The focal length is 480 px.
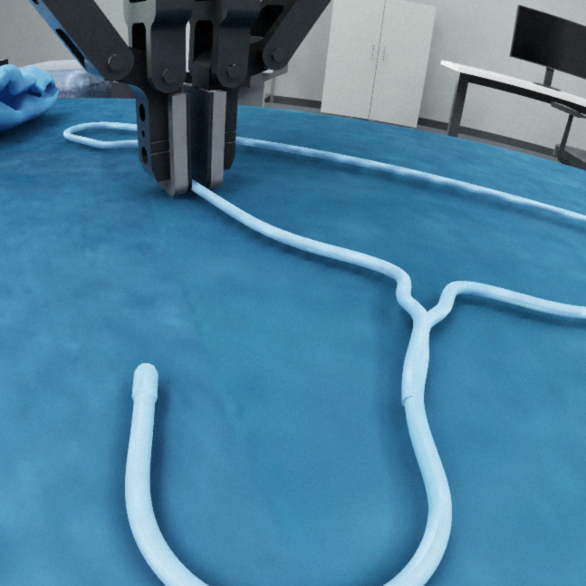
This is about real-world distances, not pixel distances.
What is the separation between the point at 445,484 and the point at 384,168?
17.2 cm

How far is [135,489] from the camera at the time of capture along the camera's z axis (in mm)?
62

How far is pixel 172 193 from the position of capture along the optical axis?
0.168 metres

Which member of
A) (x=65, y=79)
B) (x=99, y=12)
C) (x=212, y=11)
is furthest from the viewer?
(x=65, y=79)

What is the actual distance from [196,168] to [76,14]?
0.076 m

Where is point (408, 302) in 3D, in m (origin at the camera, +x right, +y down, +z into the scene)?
(0.026, 0.002, 0.108)

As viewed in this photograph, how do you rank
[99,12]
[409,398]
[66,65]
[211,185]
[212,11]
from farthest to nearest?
[66,65], [211,185], [212,11], [99,12], [409,398]

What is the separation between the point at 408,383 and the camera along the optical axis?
8.8 cm

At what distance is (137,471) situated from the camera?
0.065m

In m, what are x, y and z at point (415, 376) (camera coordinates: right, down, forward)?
(0.023, 0.016, 0.089)

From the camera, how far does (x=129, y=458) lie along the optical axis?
0.219 ft

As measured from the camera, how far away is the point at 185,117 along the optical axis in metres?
0.153

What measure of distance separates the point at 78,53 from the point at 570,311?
0.563 feet

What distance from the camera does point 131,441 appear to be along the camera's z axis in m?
0.070

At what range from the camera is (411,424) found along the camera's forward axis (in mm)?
79

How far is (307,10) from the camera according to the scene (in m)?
0.156

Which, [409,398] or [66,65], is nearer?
[409,398]

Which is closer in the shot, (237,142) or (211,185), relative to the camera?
(211,185)

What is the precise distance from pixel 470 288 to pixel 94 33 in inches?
5.12

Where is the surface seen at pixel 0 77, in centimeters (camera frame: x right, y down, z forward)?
(-15.9, -11.9, 21.1)

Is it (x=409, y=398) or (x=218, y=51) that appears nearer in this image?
(x=409, y=398)
